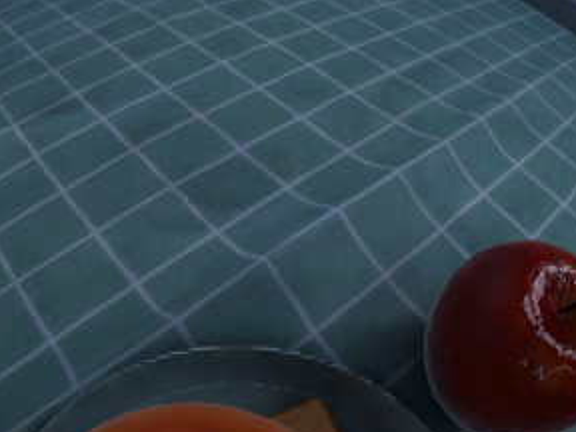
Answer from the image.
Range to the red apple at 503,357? 0.138 m
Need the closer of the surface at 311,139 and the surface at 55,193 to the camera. The surface at 55,193
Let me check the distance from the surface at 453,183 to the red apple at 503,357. 0.148 m
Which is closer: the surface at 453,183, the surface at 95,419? The surface at 95,419
